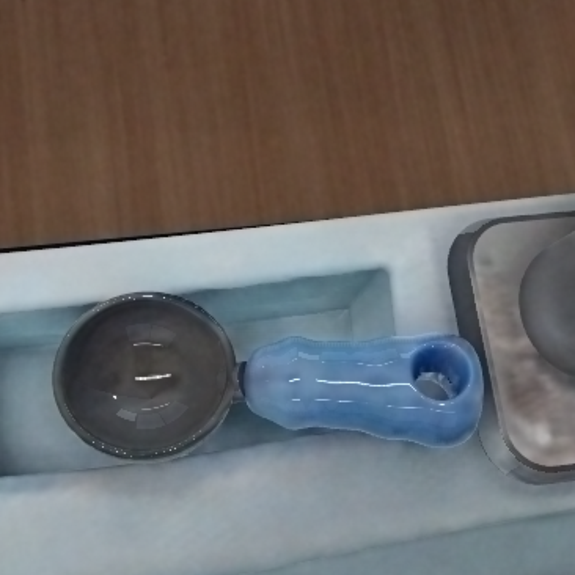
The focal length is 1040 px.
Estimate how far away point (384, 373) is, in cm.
20.0
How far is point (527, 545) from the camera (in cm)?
27.1
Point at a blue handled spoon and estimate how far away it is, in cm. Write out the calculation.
Location: (120, 355)
Edge pixels: (52, 377), (482, 377)
Size in pixels = 482 − 52 = 430 px
Real size ≈ 8.6 cm
Distance from the camera = focal length × real size / size in pixels = 1040 × 8.6 / 430 = 20.8 cm
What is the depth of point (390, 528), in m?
0.212
